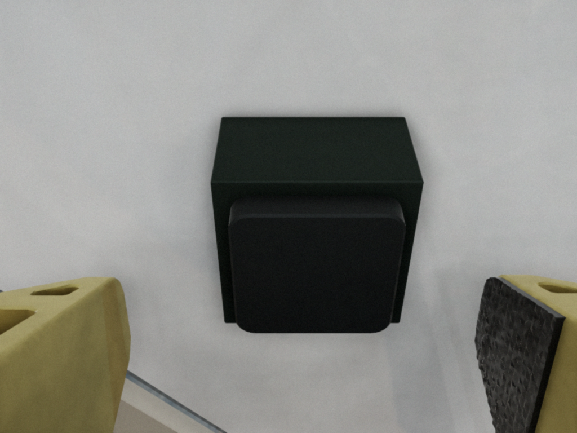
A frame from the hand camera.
To center the spot at (427, 324) on the tool axis, the gripper moves 3cm to the right and 3cm down.
To be in line with the spot at (416, 145), the fingertips should slide 2cm to the right.
Along the gripper's own axes, the spot at (403, 159) is offset from the fingertips by 2cm to the right, 2cm up and 1cm forward.
The spot at (427, 324) lies at roughly 14cm from the camera.
The forward distance from the fingertips along the gripper's axis to the spot at (416, 145) is 2cm.
